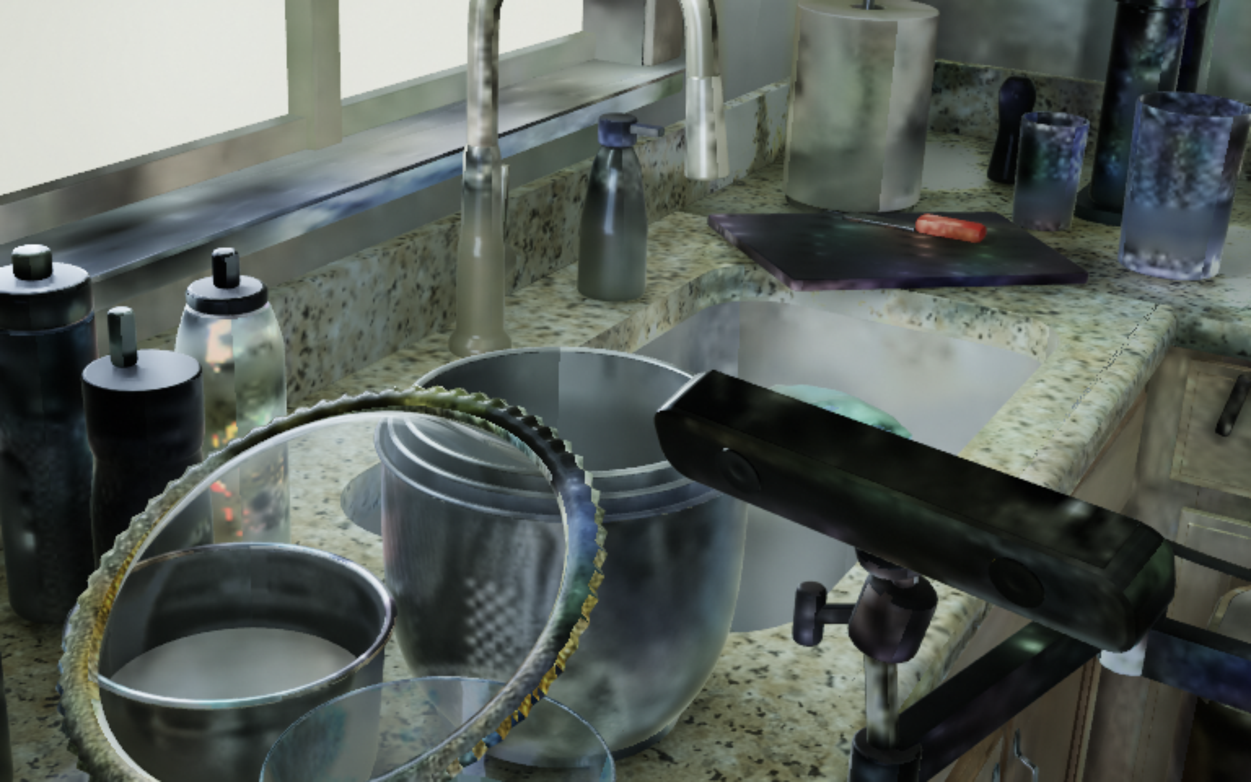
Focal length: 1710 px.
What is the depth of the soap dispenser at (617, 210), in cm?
173.7
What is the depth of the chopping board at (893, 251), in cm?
197.4
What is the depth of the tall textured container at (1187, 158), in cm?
201.2
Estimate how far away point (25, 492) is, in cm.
108.3
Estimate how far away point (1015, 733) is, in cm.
151.5
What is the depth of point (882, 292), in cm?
184.9
